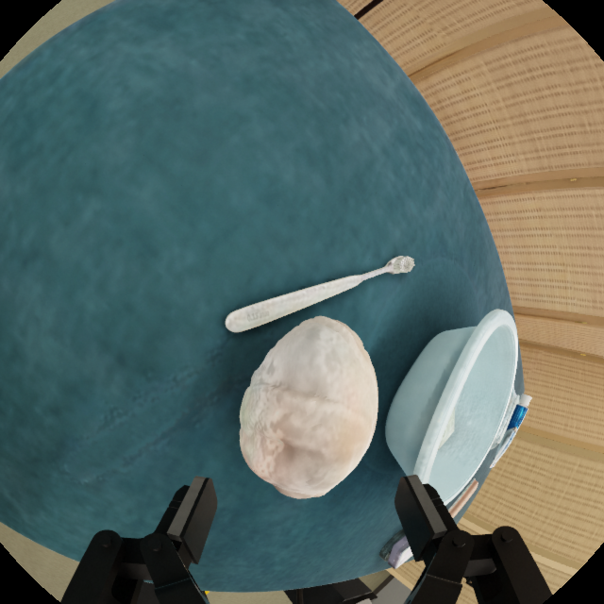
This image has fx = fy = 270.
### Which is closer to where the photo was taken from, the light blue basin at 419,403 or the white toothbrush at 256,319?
The white toothbrush.

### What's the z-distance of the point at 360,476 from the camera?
0.263 m.

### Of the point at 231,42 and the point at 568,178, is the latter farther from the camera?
Yes.

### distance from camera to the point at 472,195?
0.345 m.

